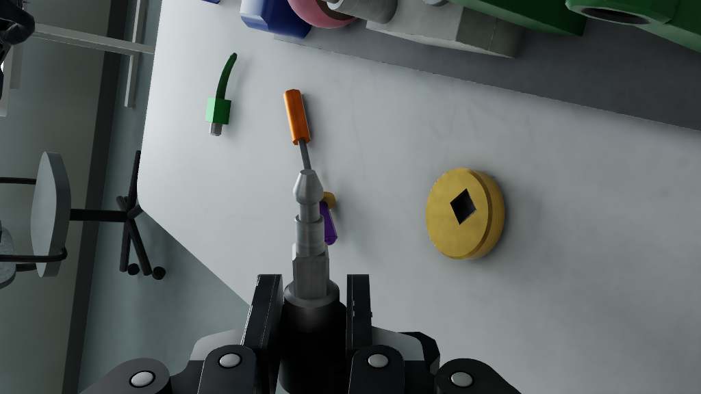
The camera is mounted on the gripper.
How far does the green connector near <215, 105> lie from the point of view of this shot?
around 57.6 centimeters

Looking at this photo, what's the depth of the gold disc near <448, 204>?
around 33.1 centimeters

Looking at this photo, what's the depth of pixel <272, 253>?
around 50.6 centimeters

Let me know the depth of pixel <391, 348>.
around 14.8 centimeters

Which would the camera see as farther away: pixel <259, 364> or the orange hexagonal rod near <300, 124>?
the orange hexagonal rod near <300, 124>

Can you see whether pixel <146, 169> or pixel <622, 252> is farther from the camera?
pixel <146, 169>

Camera distance of pixel <584, 287>?
around 27.7 centimeters

how far away is pixel <673, 300> from the camera in this shot
around 24.6 centimeters

